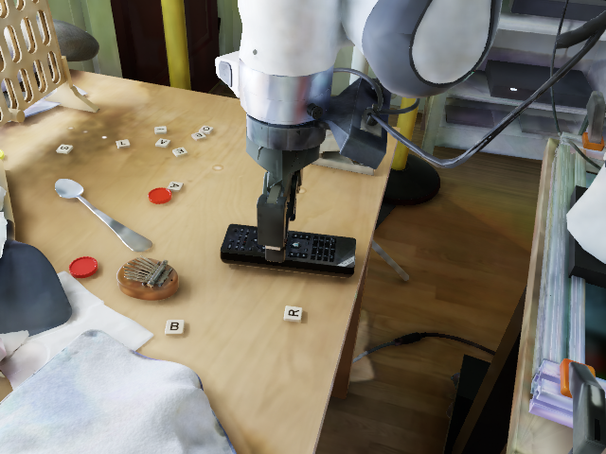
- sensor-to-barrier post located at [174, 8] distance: 153.5 cm.
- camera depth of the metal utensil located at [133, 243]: 67.1 cm.
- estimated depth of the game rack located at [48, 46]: 83.7 cm.
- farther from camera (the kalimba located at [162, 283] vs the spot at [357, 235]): The spot at [357, 235].
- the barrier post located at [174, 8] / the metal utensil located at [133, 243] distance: 108.7 cm.
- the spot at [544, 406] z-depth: 50.3 cm.
